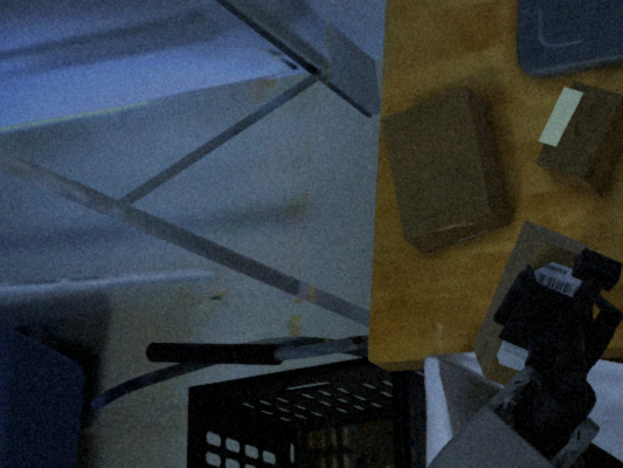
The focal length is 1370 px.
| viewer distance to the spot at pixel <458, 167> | 1.80 m. |
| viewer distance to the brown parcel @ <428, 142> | 1.83 m. |
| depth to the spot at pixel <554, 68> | 1.82 m. |
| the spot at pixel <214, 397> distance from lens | 2.08 m. |
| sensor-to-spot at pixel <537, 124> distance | 1.83 m. |
